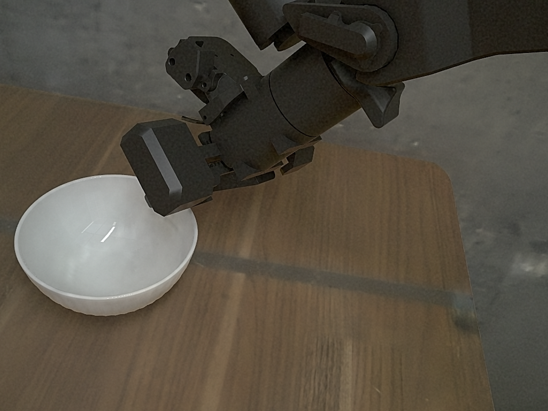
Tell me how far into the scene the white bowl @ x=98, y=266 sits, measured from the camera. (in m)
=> 0.50 metres
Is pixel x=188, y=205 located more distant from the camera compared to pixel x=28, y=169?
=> No
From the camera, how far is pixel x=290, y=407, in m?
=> 0.43 metres
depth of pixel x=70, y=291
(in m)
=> 0.47 metres
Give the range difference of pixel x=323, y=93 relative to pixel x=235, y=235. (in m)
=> -0.19 metres
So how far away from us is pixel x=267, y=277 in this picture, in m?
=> 0.52 metres
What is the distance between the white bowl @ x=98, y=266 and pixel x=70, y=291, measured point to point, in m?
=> 0.04 metres
